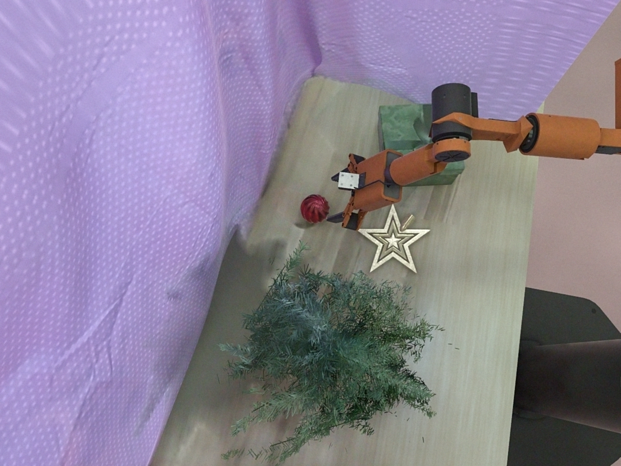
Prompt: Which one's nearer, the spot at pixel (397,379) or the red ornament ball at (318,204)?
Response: The spot at pixel (397,379)

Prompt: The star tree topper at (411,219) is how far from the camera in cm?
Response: Around 105.9 cm

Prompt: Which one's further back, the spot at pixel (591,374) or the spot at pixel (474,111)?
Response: The spot at pixel (591,374)

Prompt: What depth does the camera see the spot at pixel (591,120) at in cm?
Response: Around 72.7 cm

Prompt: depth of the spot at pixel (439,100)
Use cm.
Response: Around 71.1 cm

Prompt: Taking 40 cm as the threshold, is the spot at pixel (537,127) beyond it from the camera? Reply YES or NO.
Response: YES

